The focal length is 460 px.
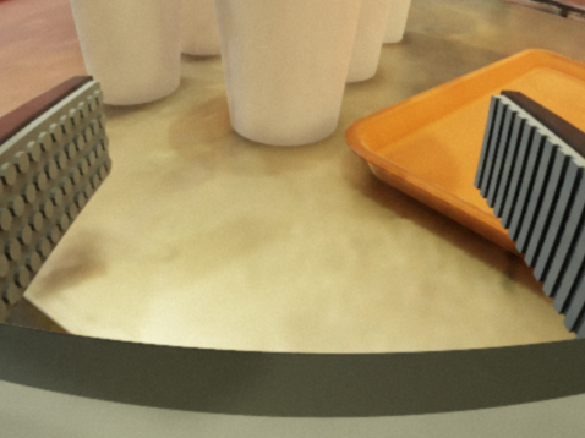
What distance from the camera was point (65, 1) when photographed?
55.8 cm

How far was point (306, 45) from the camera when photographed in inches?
7.67

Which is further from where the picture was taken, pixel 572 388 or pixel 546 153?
pixel 546 153

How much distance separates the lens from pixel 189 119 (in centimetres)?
25.3

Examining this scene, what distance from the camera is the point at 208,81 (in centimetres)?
30.0

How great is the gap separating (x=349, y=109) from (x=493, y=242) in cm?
13.0

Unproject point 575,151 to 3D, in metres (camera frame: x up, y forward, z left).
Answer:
(0.010, 0.063, -0.045)

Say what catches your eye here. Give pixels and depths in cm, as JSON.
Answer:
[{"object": "white cup", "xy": [299, 48], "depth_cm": 19.5}]

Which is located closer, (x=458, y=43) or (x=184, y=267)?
(x=184, y=267)

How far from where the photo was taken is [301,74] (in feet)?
0.67

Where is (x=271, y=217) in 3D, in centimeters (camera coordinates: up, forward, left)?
(0.1, 18.6, 0.9)

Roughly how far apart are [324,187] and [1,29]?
0.49 m

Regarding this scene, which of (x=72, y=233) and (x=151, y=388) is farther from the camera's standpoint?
(x=72, y=233)

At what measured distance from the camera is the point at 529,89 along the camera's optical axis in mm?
315

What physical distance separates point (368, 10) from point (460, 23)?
277mm

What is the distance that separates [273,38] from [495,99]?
128 millimetres

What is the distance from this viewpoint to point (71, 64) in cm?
33.2

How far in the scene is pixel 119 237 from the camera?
171mm
